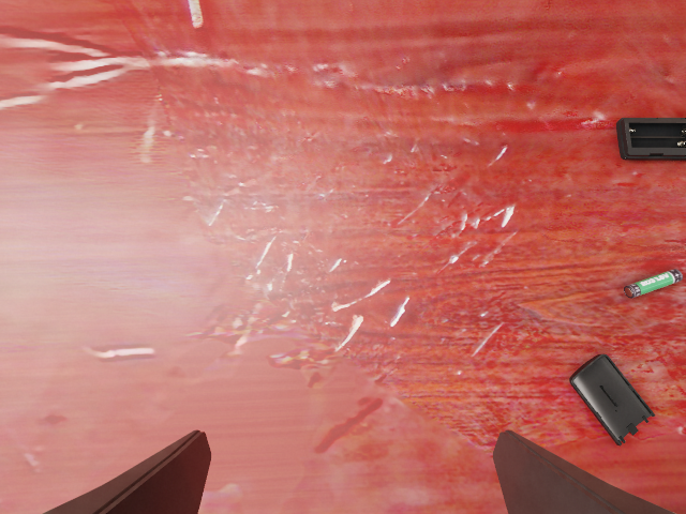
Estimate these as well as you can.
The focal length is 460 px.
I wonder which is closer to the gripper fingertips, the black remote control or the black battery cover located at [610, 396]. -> black battery cover
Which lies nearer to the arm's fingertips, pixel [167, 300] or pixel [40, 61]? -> pixel [167, 300]
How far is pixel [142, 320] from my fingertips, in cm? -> 27.8
